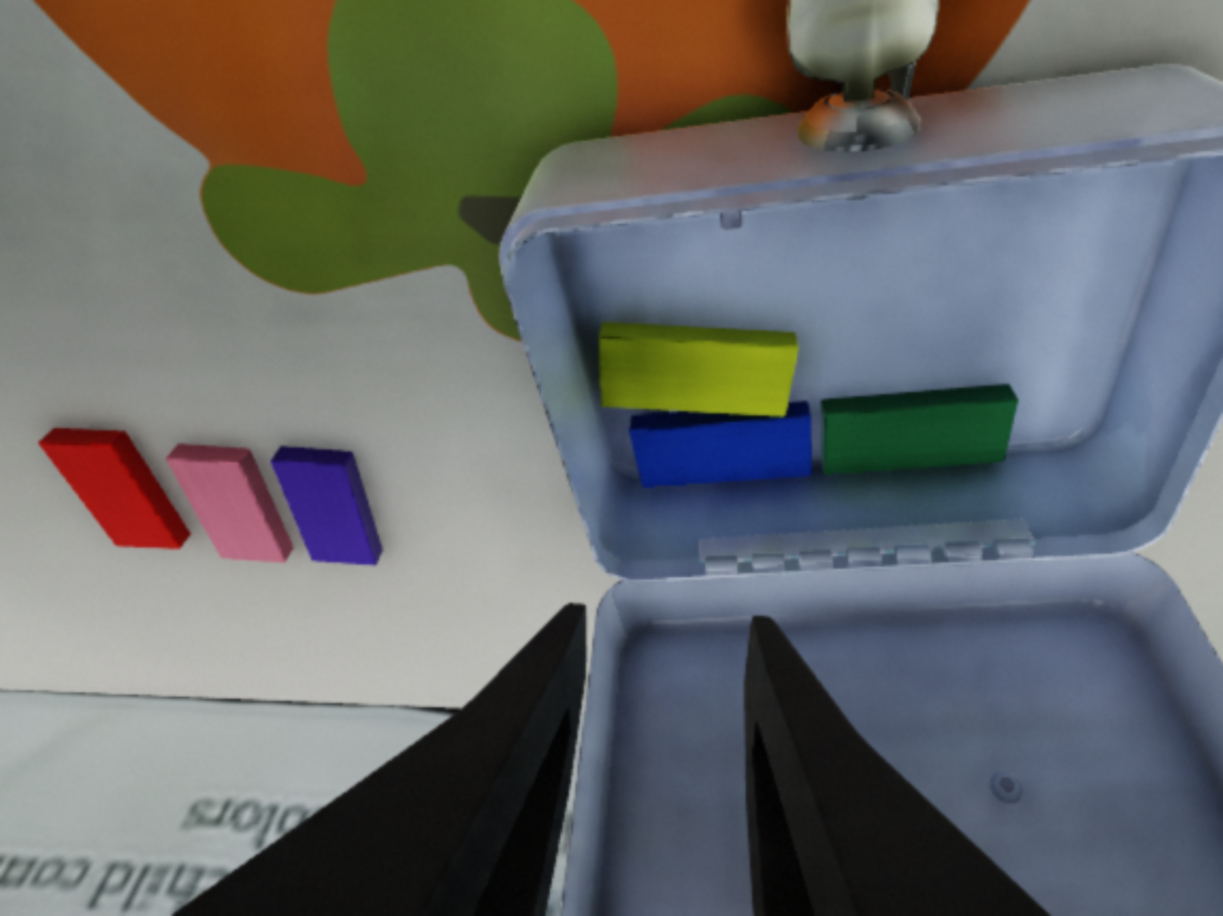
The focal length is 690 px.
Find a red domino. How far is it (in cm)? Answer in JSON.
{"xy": [84, 454], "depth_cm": 19.0}
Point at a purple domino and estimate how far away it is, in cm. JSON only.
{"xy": [329, 525], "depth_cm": 20.6}
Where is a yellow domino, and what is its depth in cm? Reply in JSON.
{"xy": [667, 384], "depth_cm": 16.1}
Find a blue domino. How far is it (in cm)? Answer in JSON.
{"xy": [744, 444], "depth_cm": 17.2}
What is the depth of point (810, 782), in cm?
6.3
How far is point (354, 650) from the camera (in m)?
0.264
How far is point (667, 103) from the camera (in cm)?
13.3
